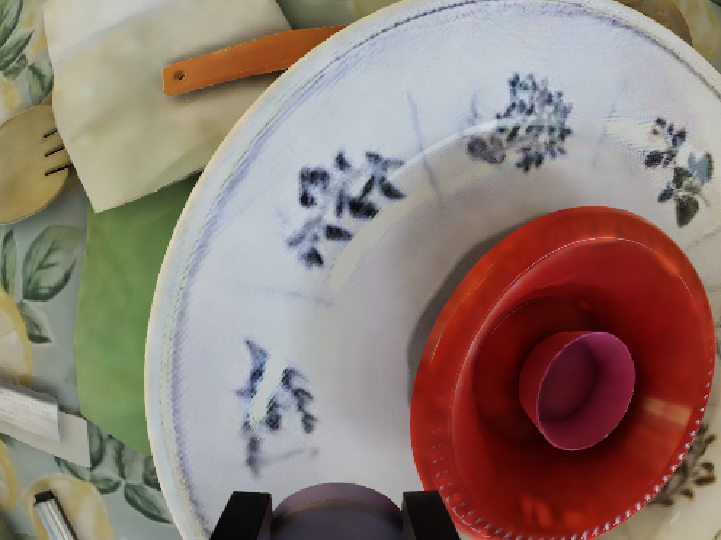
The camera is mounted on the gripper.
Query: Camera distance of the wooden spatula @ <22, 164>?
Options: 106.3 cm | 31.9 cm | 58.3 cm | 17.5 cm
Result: 17.5 cm
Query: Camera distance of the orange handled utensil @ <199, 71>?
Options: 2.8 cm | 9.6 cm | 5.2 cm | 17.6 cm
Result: 17.6 cm
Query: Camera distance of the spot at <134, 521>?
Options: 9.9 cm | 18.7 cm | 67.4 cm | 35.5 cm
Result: 18.7 cm
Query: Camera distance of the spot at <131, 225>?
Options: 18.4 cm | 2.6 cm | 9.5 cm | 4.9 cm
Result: 18.4 cm
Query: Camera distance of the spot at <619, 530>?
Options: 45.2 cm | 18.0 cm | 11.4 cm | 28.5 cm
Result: 18.0 cm
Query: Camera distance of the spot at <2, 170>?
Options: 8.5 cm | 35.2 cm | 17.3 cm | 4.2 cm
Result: 17.3 cm
